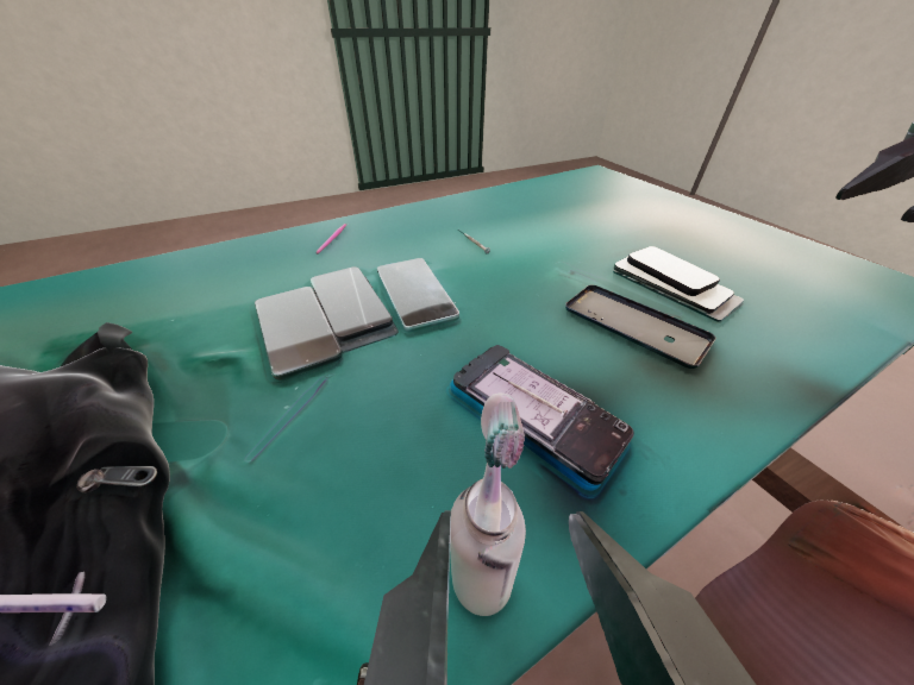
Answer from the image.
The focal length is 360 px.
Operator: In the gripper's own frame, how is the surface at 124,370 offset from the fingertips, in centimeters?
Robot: left: 34.2 cm, then down: 2.5 cm, then forward: 24.7 cm
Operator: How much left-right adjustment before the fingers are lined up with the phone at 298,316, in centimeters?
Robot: left: 21.9 cm
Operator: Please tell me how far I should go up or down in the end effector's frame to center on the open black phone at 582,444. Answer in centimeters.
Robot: down: 7.7 cm
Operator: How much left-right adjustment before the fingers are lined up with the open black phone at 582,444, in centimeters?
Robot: right: 9.4 cm
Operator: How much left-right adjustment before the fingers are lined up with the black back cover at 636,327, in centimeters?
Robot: right: 21.5 cm
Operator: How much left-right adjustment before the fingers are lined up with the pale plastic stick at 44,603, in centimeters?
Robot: left: 22.3 cm
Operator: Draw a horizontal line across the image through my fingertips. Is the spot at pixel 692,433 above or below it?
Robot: above
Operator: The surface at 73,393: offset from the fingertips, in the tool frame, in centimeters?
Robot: left: 32.6 cm, then down: 2.6 cm, then forward: 18.4 cm
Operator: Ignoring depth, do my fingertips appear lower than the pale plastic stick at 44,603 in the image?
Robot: no
